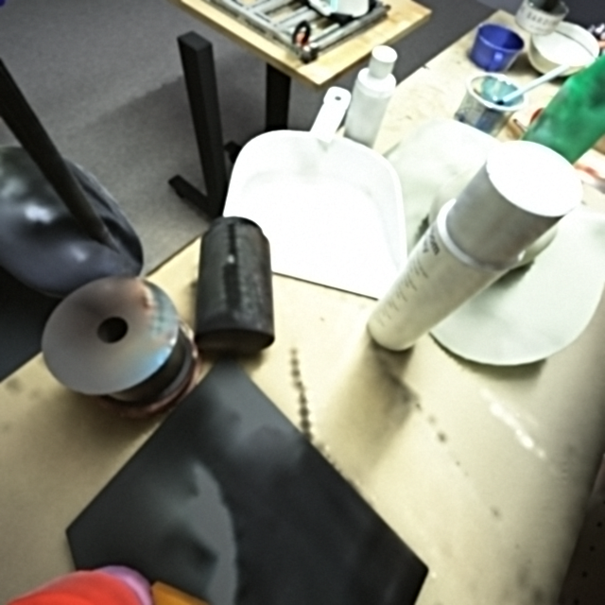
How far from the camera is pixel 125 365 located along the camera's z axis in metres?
0.27

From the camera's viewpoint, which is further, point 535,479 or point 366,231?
point 366,231

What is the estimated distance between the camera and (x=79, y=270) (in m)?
0.56

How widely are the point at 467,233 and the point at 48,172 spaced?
505 millimetres

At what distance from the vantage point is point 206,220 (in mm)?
1619

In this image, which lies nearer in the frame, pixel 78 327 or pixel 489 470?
pixel 78 327

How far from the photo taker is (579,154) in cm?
52.6

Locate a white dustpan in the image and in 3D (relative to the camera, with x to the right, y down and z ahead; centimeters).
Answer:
(316, 233), at (2.0, -9.9, 48.2)

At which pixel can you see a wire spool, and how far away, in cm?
[121,363], 26.5 cm

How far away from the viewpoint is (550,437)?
391mm

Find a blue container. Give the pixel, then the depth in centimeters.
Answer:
(487, 46), 70.5 centimeters

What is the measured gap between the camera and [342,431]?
36.7cm

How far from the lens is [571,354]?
1.454 ft

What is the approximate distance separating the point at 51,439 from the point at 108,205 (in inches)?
17.20

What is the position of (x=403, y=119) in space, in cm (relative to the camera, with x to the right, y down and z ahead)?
(18.9, -34.3, 62.9)

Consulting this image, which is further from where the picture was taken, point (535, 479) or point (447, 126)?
point (447, 126)

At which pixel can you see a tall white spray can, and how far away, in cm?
[432, 266], 26.5 cm

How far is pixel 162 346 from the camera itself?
10.81 inches

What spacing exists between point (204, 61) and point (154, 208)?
0.84 metres

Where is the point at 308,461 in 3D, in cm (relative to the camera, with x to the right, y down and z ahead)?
(0.6, 16.0, 33.6)

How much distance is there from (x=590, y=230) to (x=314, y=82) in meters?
0.72
